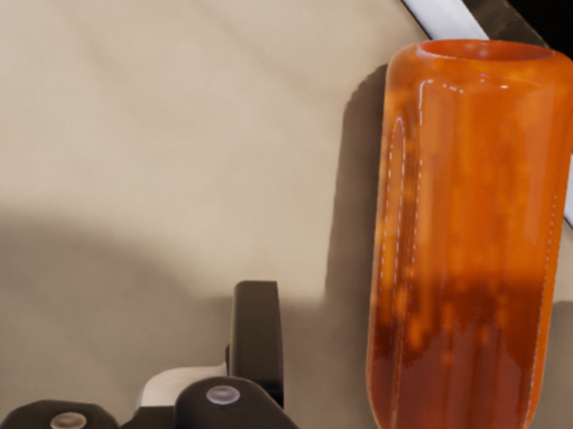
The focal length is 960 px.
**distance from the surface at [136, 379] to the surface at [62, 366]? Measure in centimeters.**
They're about 1.5 centimetres apart.

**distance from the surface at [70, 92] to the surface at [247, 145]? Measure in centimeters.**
They're about 3.2 centimetres apart.

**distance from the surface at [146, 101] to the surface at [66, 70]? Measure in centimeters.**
They're about 1.5 centimetres apart.

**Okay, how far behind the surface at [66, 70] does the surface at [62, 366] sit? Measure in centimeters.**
That's about 2.8 centimetres.

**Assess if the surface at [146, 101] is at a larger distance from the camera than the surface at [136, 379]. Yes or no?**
No

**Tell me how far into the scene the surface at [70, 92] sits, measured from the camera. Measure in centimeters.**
That's 16.7 centimetres.

